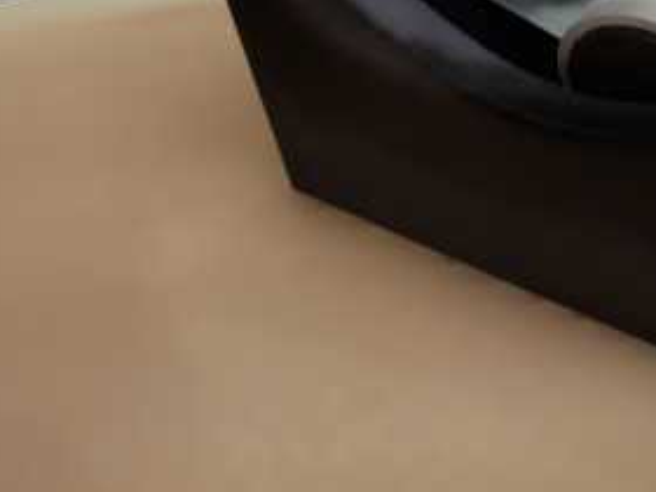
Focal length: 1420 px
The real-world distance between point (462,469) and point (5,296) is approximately 9.9 cm.
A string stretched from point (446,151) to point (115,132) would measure 9.4 cm.
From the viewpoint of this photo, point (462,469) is 22.4 cm away.
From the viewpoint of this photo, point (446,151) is 24.0 cm away.
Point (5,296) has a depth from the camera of 27.1 cm.
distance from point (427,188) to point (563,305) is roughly 3.1 cm
